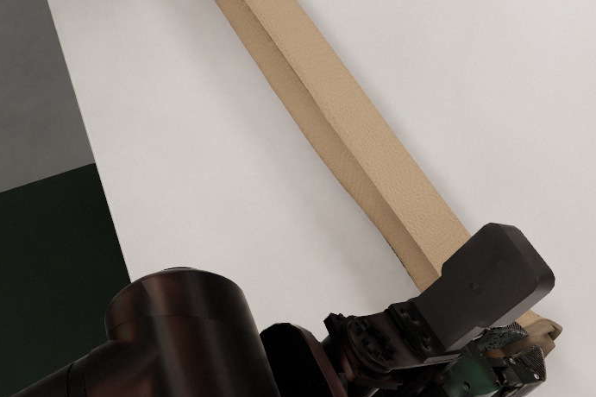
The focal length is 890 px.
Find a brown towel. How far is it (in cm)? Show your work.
Location: (323, 74)
Endpoints: (257, 65), (314, 24)
Span in pixels = √((314 - 257)² + (65 - 24)²) = 70 px
Physical span ≈ 7.5 cm
Distance from the camera = focal length × physical span / span in pixels = 890 × 7.5 / 70 = 95.4 cm
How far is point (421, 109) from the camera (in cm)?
94.1
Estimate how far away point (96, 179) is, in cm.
145.2
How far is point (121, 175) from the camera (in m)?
0.914
